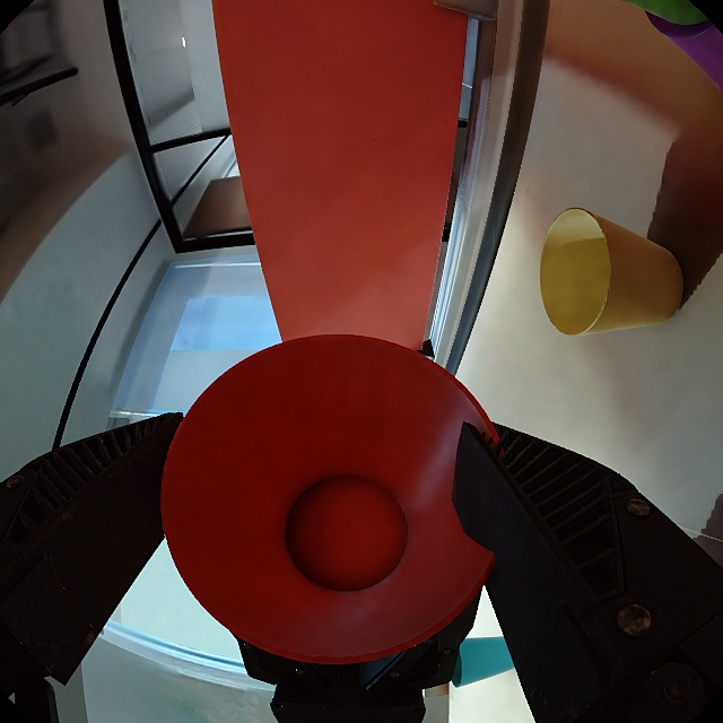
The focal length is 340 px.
Query: What's the range from the camera to the red plastic cup at x=329, y=463? [centimeters]
Result: It's roughly 13.2 cm from the lens.
Query: How far from the camera would you say the point at x=304, y=243 is? [centimeters]
Result: Somewhere near 51.1 cm.
Query: I need the depth offset of the point at x=255, y=162 relative to the yellow plastic cup at x=584, y=271, please. [centimeters]
Result: Just about 20.3 cm.
